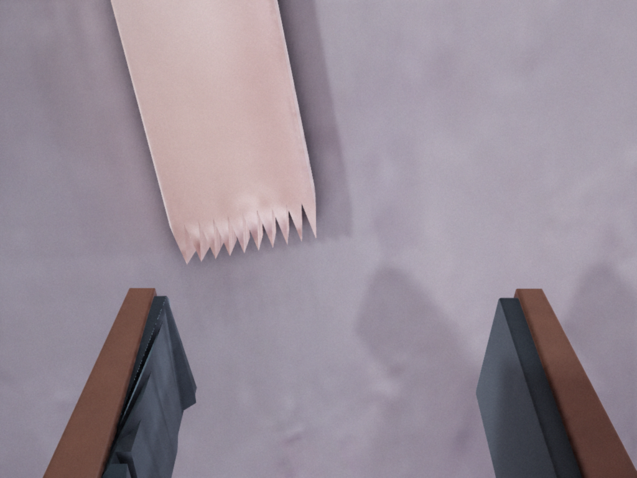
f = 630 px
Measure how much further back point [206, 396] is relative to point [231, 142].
0.037 meters.
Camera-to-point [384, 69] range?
0.174 meters.
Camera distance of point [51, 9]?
0.169 meters.
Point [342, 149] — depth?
0.180 meters.
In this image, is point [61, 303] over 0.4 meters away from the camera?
No.
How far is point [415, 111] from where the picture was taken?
0.177 meters.
